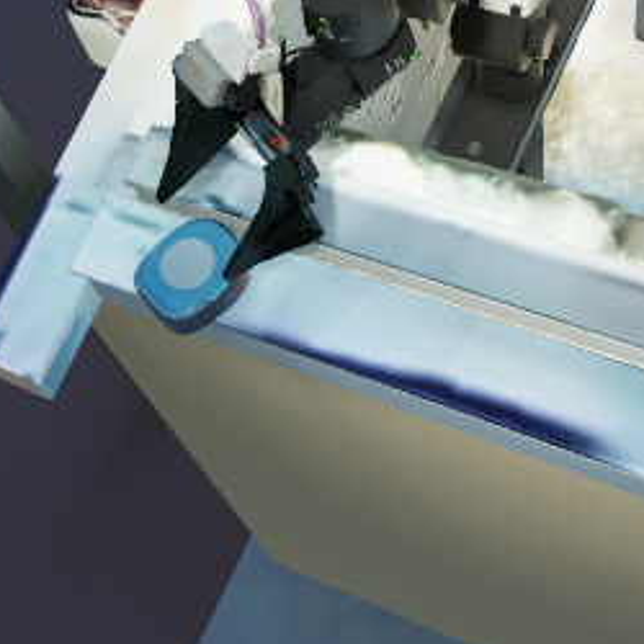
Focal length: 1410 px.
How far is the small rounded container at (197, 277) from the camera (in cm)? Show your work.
Real size ≈ 7.4 cm
Edge pixels: (165, 237), (224, 311)
Size in the image = sqrt((224 - 165)^2 + (311 - 237)^2) = 95 px
Distance = focal length * real size / size in the image = 1410 * 7.4 / 95 = 109.8 cm
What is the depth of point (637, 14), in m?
2.001
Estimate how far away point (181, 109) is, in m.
1.025
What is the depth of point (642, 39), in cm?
205.4
